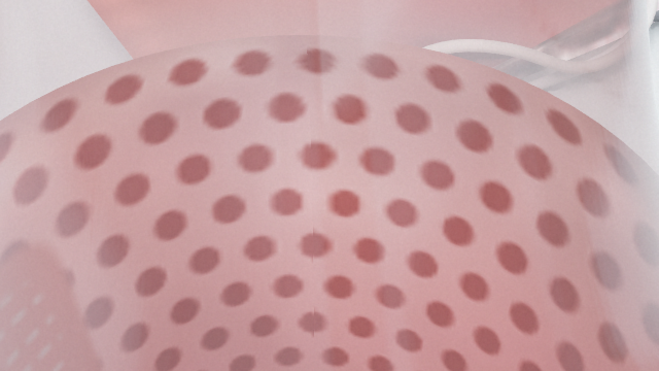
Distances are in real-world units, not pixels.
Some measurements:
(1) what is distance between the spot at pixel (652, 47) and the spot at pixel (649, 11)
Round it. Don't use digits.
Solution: Two centimetres
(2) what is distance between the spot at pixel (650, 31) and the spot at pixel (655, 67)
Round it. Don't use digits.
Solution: Three centimetres
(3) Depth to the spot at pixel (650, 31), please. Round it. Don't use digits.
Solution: Thirty-three centimetres
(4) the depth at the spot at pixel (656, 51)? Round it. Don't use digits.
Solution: Thirty-two centimetres
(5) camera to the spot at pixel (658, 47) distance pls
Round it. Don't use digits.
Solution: Thirty-two centimetres
